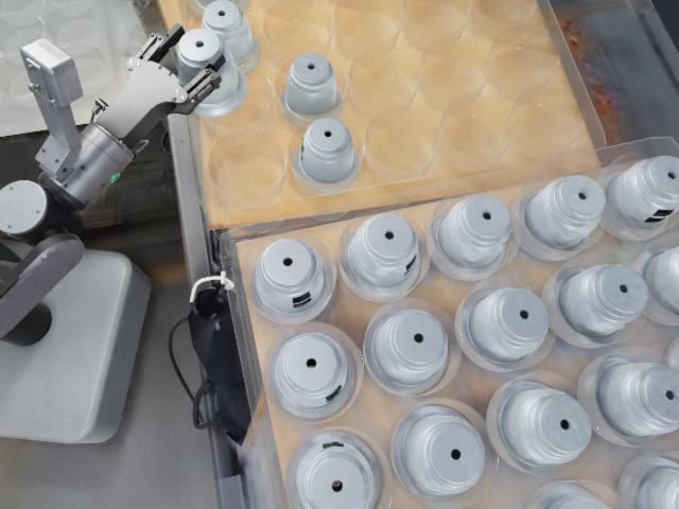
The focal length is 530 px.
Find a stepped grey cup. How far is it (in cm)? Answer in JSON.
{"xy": [294, 354], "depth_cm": 49.1}
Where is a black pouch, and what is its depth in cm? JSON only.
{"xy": [218, 337], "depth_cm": 82.0}
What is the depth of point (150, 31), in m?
0.949
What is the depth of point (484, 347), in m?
0.554
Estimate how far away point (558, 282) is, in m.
0.602
